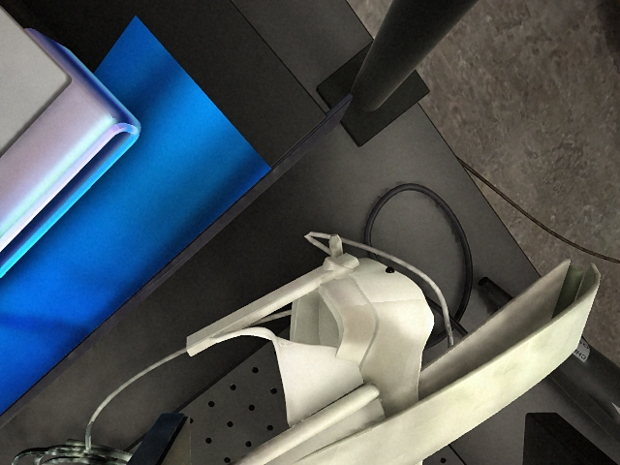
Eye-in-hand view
Prompt: The spot at pixel (x=487, y=122) vs the spot at pixel (x=249, y=449): how much deeper into the scene is the first (cm)?
Response: 71.1 centimeters

Prompt: I need the actual distance from the spot at pixel (x=249, y=449) to the spot at pixel (x=489, y=407), not the on-screen one. In cm, please.
Response: 21.6 centimeters

Prompt: Measure how far the off-white plastic assembly at (x=328, y=358) and the spot at pixel (x=369, y=234) are from each other. In cm, please.
Response: 12.0 centimeters

Prompt: Which one's nearer, the off-white plastic assembly at (x=328, y=358) or the spot at pixel (x=369, y=234)?
Response: the off-white plastic assembly at (x=328, y=358)

Prompt: What's the camera's distance to the spot at pixel (x=489, y=407) (cm)?
Response: 19.6 centimeters

Prompt: As seen in the photo, which lies farther from the camera: the spot at pixel (x=381, y=297) or the spot at pixel (x=605, y=226)?
Response: the spot at pixel (x=605, y=226)

Prompt: Could you estimate how far the spot at pixel (x=530, y=232) is from the camera (cm)?
Response: 106.6 centimeters

